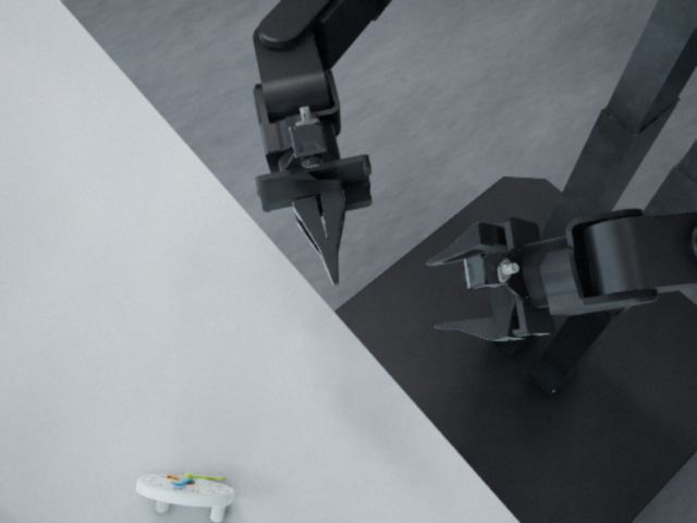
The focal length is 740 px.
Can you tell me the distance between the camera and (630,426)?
1.28 meters

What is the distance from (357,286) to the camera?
5.544 ft

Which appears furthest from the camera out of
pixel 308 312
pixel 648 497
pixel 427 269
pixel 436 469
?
pixel 427 269

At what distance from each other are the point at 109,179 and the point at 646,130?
2.080ft

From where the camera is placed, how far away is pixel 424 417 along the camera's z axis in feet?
2.60

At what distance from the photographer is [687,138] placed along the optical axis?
188.3 cm

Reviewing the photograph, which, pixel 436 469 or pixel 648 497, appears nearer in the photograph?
pixel 436 469

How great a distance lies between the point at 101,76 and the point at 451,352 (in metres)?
0.75

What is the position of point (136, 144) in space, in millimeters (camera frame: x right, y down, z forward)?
(-274, -151, 957)

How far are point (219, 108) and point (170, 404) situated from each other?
1.26m

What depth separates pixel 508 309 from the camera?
24.92 inches

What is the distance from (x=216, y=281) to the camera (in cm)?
86.7

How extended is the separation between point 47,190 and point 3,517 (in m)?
0.39

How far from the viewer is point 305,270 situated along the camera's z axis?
1707 millimetres

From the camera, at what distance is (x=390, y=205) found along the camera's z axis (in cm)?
178.9

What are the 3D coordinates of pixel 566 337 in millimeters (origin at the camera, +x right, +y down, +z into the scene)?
(333, 115, 1127)

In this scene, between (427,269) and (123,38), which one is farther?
(123,38)

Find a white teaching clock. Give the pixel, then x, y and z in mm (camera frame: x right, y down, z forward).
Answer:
[156, 485], at (-178, 207, 684)
